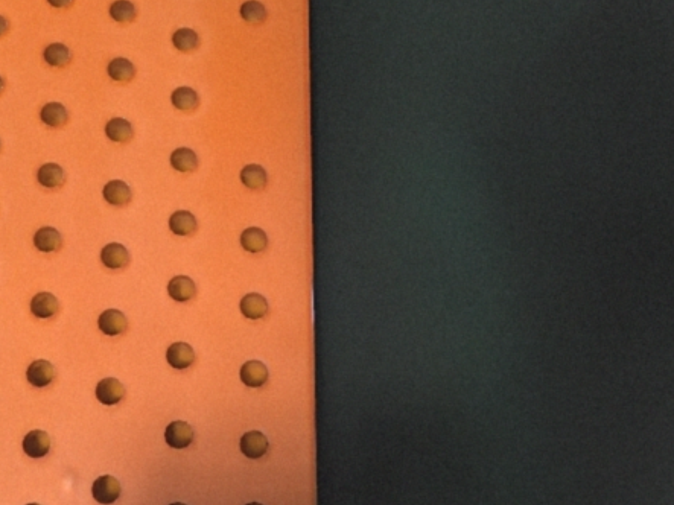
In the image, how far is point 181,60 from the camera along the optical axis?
0.168 metres

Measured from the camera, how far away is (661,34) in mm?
209

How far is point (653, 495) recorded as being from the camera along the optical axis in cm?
15.9

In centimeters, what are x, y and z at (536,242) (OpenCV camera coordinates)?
(5.7, 0.1, 17.9)

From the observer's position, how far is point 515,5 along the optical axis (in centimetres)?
20.5

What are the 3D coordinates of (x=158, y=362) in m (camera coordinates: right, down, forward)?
(-0.049, 0.031, 0.137)

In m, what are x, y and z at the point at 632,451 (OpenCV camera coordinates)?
(0.083, 0.060, 0.162)

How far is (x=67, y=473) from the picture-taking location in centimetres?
12.4

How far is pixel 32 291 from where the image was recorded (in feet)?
0.453

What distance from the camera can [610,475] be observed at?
0.159 metres

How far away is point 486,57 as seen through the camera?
19.7cm

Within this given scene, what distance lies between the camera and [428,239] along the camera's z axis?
17.3cm
